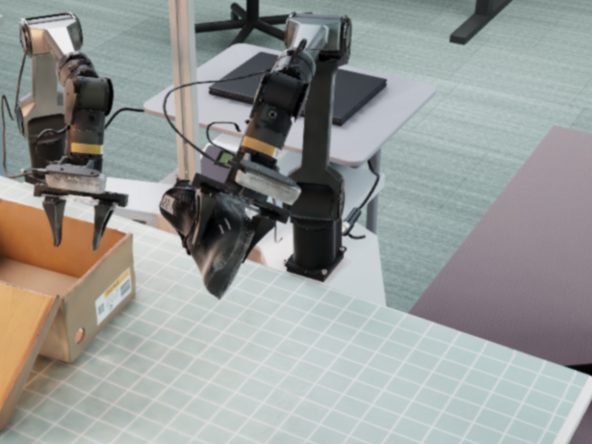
Determine whether the surface at (168,177) is positioned at a distance of less than 3 meters from the camera. Yes or no? Yes
Determine whether the surface at (325,304) is positioned at a distance of less than 1 meter from the camera. Yes or no? No
Determine whether the surface at (205,313) is positioned at a distance of less than 4 meters from the camera. Yes or no? Yes
Determine whether the surface at (567,349) is positioned at a distance of less than 6 meters from the camera. Yes or no? Yes
Determine whether the surface at (271,61) is positioned at a distance of less than 1 meter from the camera. Yes or no? No
Determine whether the surface at (379,124) is positioned at a distance of less than 1.1 meters from the camera. Yes or no? No
